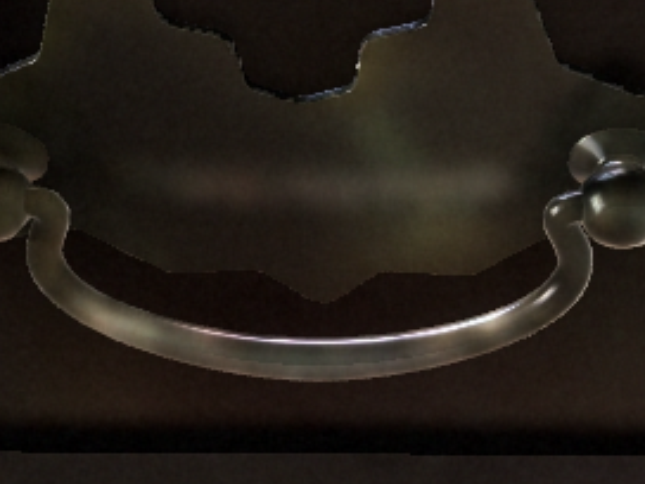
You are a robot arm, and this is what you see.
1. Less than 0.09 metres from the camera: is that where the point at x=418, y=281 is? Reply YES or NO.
NO
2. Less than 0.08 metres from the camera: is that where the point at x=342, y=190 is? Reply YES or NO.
NO
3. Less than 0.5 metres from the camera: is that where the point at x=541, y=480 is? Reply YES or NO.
YES
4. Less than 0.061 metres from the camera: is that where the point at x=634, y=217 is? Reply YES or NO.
NO
